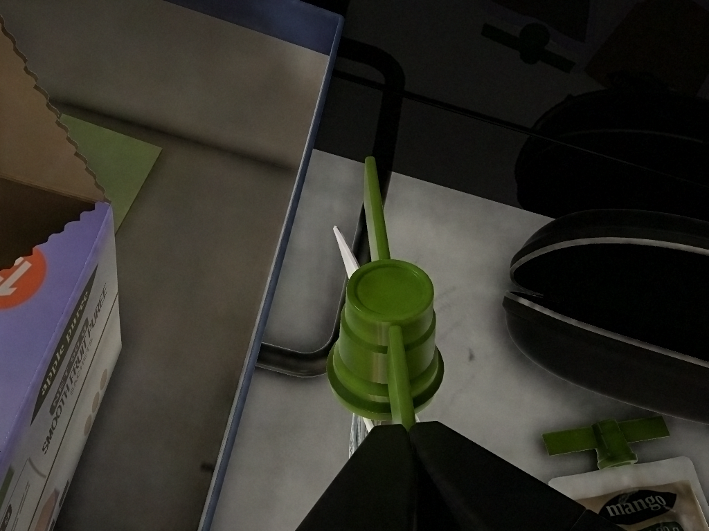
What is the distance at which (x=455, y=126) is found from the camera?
1.247ft

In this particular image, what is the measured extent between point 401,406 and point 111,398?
270 millimetres

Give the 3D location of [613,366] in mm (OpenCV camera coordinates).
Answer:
(114, 45, 375)

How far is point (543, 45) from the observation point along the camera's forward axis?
0.34 meters

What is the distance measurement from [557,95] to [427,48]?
0.06m

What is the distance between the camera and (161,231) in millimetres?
391

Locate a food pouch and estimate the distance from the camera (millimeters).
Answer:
(387, 370), 123 millimeters

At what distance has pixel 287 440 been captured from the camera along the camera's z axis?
0.38 meters

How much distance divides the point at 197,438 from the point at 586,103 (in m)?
0.22

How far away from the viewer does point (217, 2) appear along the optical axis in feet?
1.09

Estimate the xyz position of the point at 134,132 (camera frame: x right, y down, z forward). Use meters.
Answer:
(-0.106, -0.064, 0.411)

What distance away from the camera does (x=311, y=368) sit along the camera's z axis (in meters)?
0.38

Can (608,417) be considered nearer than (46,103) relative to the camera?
No

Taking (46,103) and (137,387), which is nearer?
(46,103)

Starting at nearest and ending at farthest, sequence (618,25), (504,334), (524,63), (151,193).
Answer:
(618,25)
(524,63)
(151,193)
(504,334)

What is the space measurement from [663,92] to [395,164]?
0.13 metres

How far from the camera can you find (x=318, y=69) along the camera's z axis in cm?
35.1

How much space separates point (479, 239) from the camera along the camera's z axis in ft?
1.49
